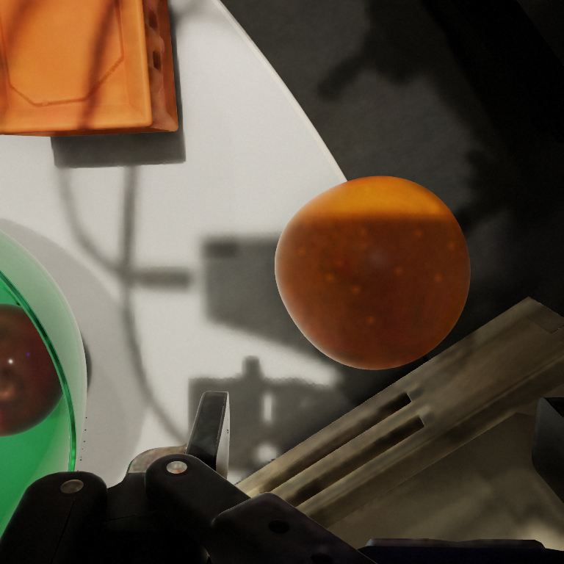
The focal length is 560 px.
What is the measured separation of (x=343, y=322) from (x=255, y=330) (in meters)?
0.076

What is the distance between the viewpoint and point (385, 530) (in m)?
0.275

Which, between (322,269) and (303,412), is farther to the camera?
(303,412)

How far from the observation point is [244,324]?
25.3cm

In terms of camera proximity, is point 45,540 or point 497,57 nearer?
point 45,540

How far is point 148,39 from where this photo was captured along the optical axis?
18.8 centimetres

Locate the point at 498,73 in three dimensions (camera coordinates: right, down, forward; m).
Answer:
(0.356, -0.343, 0.923)

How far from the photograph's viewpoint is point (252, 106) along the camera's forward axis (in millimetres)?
230

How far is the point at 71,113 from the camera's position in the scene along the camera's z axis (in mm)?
179

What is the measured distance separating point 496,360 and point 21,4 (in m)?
0.206

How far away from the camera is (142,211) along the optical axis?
0.788 ft

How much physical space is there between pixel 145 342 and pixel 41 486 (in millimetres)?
155

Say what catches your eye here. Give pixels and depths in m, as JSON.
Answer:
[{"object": "orange fruit", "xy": [376, 272], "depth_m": 0.173}]

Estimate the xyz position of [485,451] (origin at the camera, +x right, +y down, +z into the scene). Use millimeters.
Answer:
(96, 80, 266)

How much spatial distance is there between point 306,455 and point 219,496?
0.513 feet

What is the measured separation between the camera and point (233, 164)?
23.6cm

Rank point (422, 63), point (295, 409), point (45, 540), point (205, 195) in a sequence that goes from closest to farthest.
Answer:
point (45, 540)
point (205, 195)
point (295, 409)
point (422, 63)

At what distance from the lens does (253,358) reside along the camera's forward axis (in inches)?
10.12
